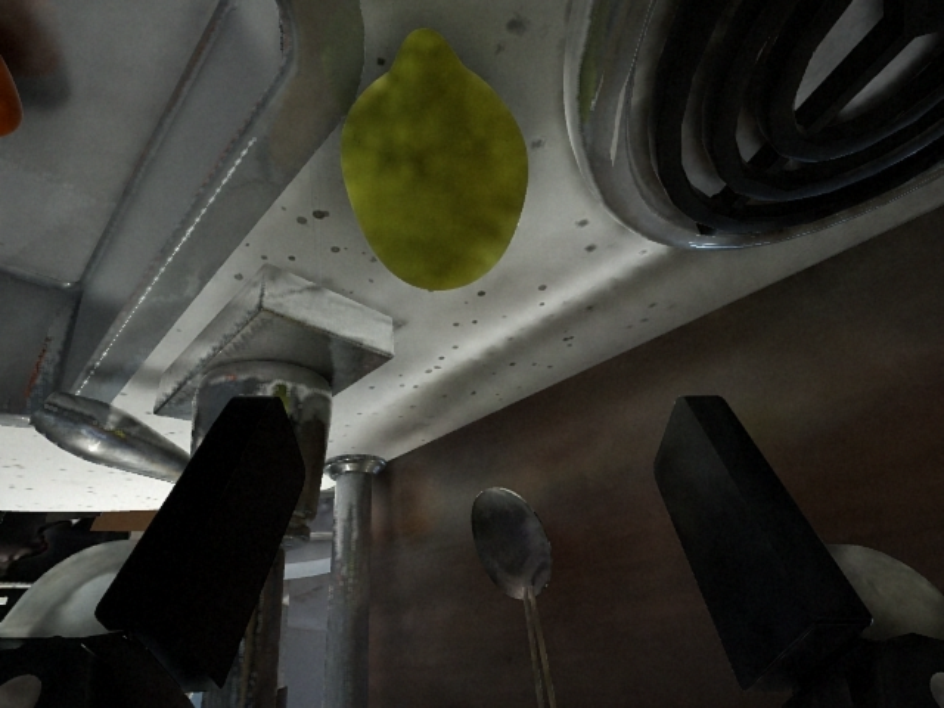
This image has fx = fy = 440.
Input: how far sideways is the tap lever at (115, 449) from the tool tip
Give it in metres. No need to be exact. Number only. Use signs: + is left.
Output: 0.13
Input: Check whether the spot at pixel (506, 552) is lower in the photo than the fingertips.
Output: yes
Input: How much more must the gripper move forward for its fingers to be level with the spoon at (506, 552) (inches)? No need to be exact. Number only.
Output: 1
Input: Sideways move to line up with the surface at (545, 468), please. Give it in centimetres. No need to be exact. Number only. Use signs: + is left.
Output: -4
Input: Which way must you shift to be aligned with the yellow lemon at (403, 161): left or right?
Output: left
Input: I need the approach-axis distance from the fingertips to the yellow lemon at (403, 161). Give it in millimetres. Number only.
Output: 17
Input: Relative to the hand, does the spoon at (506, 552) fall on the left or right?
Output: right
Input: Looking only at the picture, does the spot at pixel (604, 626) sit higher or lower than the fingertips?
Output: lower
